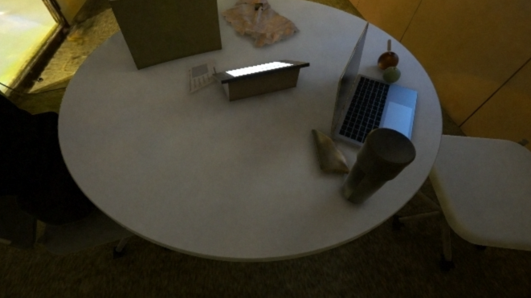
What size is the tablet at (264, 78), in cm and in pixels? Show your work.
True size ~ 27.0 cm
Edge pixels: (223, 87), (299, 72)
Apparent size = sqrt((299 - 223)**2 + (87 - 72)**2) = 77 px
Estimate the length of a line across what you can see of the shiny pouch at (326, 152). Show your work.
True size ~ 6.7 cm
Edge pixels: (316, 155), (338, 149)
Apparent size = sqrt((338 - 316)**2 + (155 - 149)**2) = 23 px
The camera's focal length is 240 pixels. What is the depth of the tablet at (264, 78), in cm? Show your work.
Depth = focal length * true size / apparent size = 240 * 27.0 / 77 = 84.2 cm
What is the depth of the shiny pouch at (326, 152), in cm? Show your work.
Depth = focal length * true size / apparent size = 240 * 6.7 / 23 = 69.9 cm
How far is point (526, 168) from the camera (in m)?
0.956
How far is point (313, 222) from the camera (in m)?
0.575
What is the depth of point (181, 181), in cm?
64.6
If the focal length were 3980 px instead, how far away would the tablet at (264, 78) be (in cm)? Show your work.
Depth = focal length * true size / apparent size = 3980 * 27.0 / 77 = 1395.6 cm
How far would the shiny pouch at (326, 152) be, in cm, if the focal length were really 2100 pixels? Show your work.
Depth = focal length * true size / apparent size = 2100 * 6.7 / 23 = 611.7 cm
